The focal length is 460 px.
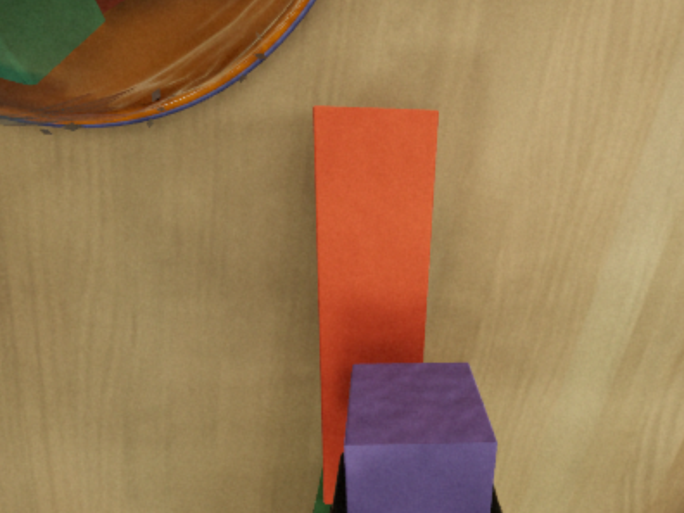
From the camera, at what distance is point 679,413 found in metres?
0.231

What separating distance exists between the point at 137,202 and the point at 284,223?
69 millimetres

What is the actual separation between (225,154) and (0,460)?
9.03 inches

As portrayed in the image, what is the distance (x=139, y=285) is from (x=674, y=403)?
0.960ft

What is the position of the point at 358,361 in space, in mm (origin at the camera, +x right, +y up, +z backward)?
(6, -37, -159)

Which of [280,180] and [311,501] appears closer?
[280,180]

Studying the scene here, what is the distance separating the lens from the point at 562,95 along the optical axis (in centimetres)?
19.5

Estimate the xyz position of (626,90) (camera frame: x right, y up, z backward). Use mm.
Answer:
(124, 72, -191)

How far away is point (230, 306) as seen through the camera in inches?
9.48

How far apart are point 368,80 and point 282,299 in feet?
0.366

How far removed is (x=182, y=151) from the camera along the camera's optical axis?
0.725 feet

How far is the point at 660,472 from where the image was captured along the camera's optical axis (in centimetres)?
24.3

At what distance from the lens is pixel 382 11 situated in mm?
195

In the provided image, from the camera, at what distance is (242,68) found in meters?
0.203

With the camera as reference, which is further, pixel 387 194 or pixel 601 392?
pixel 601 392

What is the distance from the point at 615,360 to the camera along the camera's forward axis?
22.6 centimetres

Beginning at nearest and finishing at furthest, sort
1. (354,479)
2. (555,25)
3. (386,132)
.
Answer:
(354,479) → (386,132) → (555,25)
